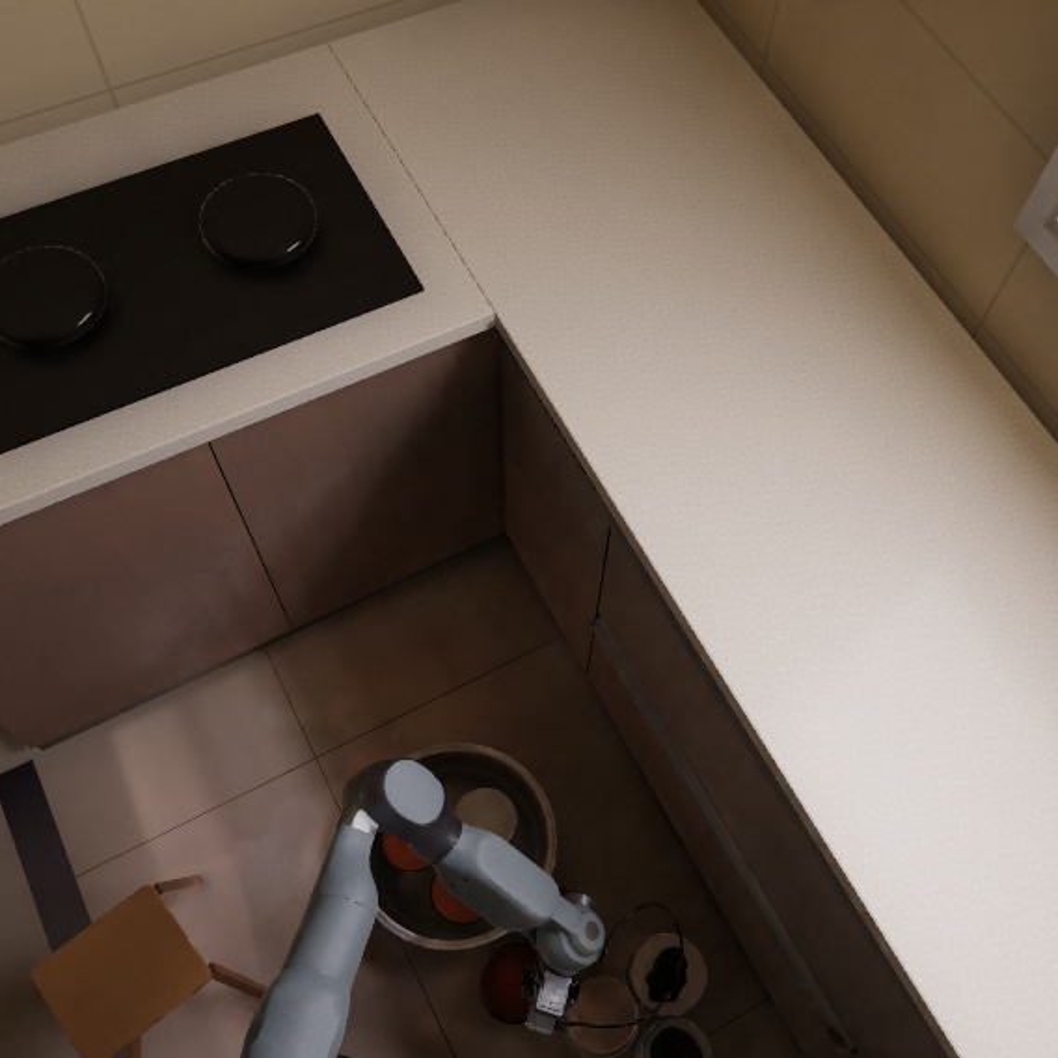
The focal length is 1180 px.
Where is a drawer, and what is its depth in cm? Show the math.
Location: (790, 988)
Endpoints: (592, 644), (833, 1057)
Size in the image = √((833 - 592)² + (1057 - 644)²) = 478 px
Actual size ≈ 78.8 cm
Distance = focal length × actual size / size in the image = 1180 × 78.8 / 478 = 194.5 cm
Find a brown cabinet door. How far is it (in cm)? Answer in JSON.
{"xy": [403, 464], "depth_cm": 200.8}
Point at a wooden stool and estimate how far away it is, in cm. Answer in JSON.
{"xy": [108, 999], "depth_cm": 179.5}
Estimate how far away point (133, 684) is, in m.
2.158
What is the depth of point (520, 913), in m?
1.641
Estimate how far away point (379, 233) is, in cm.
177.7
